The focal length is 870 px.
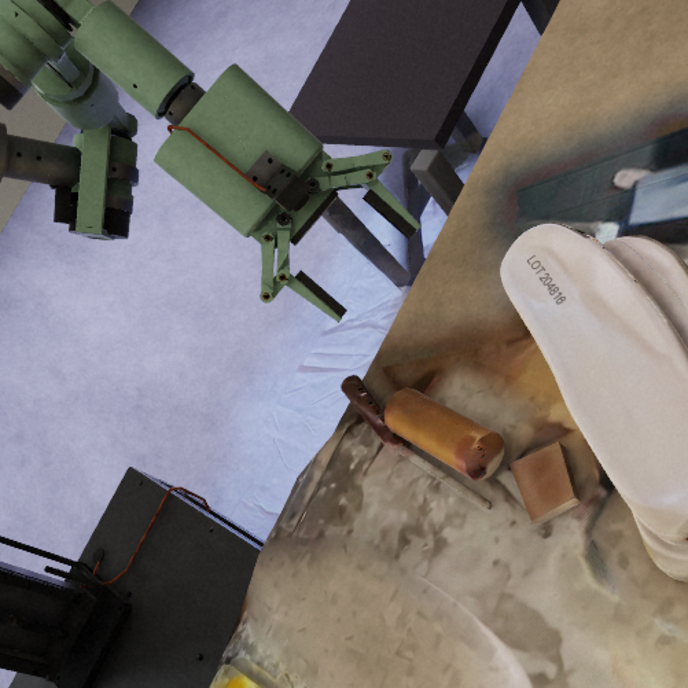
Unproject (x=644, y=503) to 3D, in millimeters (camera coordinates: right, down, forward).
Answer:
(196, 104, 566)

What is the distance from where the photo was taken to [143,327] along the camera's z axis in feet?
8.16

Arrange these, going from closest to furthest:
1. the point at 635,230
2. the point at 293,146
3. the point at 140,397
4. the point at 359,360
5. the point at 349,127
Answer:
the point at 293,146 < the point at 635,230 < the point at 349,127 < the point at 359,360 < the point at 140,397

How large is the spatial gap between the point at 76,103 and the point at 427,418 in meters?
0.42

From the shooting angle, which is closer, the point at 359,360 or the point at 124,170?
the point at 124,170

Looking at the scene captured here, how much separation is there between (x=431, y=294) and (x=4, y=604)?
870 millimetres

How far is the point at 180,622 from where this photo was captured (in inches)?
50.25

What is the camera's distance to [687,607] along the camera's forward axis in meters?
0.56

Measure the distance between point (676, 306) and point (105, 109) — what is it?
554mm

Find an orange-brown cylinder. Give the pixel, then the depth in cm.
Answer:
(444, 425), 70.4 cm

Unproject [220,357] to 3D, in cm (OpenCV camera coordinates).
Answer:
(-30.9, 3.5, 218.2)

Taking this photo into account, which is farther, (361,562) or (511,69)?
(511,69)

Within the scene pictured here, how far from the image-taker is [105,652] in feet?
4.40

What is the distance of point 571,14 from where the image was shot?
0.90 meters

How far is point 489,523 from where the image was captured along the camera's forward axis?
0.68m

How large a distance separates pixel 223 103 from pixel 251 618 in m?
0.45

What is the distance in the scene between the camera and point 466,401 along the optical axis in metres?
0.76

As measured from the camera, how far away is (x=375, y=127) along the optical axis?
1437 mm
